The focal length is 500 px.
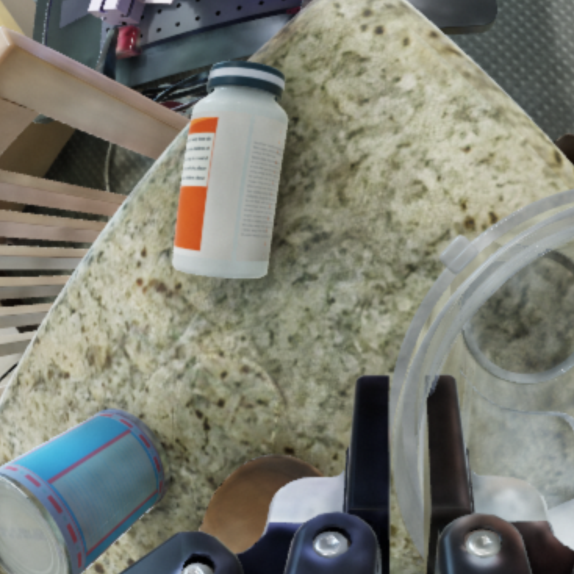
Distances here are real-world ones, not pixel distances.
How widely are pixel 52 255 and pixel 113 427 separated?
28.1 centimetres

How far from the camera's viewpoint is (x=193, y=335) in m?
0.295

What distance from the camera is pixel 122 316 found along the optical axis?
310 mm

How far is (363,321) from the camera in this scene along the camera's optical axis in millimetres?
262

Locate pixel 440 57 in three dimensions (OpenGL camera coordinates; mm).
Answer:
(76, 124, -237)

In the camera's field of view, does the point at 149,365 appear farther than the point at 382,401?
Yes

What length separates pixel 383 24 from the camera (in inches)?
9.63

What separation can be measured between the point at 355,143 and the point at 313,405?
14.6 centimetres

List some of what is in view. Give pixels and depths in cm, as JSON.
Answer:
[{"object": "can", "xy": [49, 491], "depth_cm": 21.9}, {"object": "wooden chair", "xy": [41, 83], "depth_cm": 28.3}]

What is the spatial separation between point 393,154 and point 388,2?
90mm

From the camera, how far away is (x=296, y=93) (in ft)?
0.862

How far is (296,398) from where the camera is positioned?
0.278 m

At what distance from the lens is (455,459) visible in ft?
0.239

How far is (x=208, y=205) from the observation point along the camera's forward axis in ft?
0.753

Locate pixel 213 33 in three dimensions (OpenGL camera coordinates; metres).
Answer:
(-0.095, 0.285, -0.516)

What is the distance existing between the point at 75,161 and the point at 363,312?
1477mm

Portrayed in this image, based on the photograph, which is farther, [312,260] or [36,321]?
[36,321]

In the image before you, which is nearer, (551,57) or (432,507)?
(432,507)
